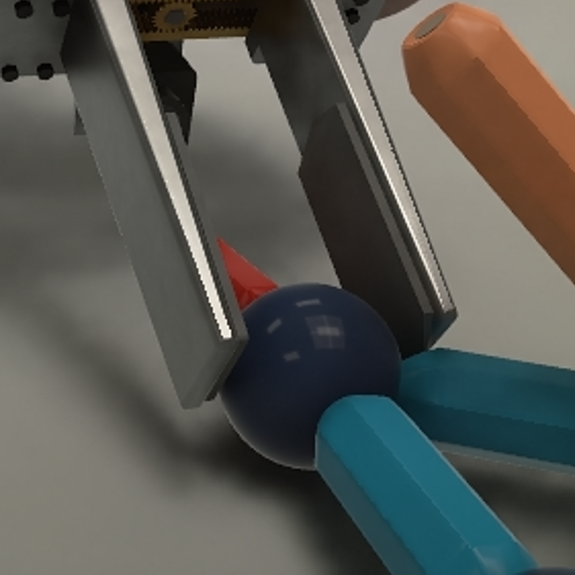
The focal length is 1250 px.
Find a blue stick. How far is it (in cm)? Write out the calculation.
Position in the image: (381, 473)
Endpoints: (370, 542), (454, 468)
Apparent span = sqrt((454 - 370)^2 + (542 - 468)^2) = 112 px
Physical span ≈ 1.7 cm
Distance from the camera = focal length * physical span / apparent span = 1250 * 1.7 / 112 = 19.0 cm
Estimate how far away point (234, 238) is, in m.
0.33
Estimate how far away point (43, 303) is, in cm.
28.7
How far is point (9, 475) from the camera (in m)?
0.23
